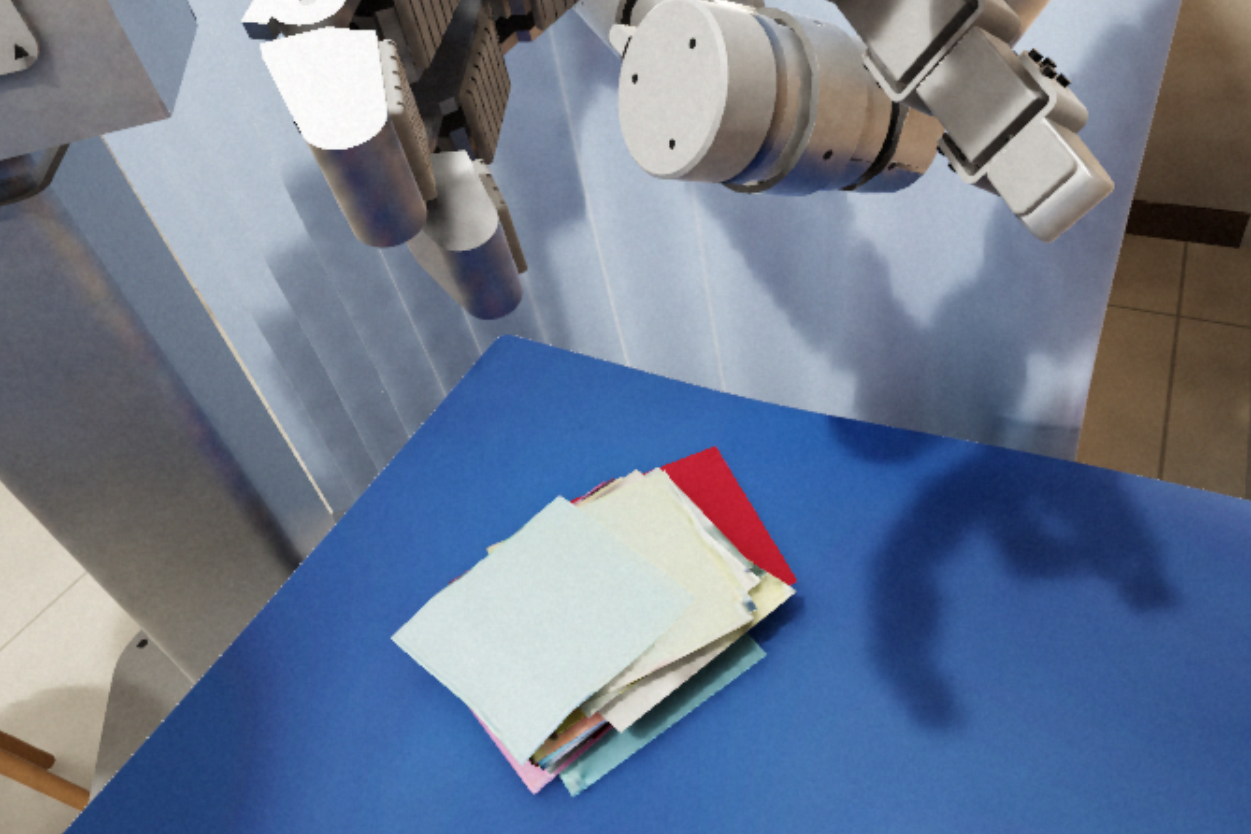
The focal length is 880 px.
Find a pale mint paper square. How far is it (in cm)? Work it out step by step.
Position in the image: (545, 627)
Endpoints: (462, 701), (620, 542)
Apparent size = √((620 − 462)² + (701 − 542)²) = 224 px
Real size ≈ 13.9 cm
Depth = focal length × real size ÷ apparent size = 880 × 13.9 ÷ 224 = 54.6 cm
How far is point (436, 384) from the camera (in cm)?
116.3
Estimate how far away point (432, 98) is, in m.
0.176
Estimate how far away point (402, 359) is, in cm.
113.8
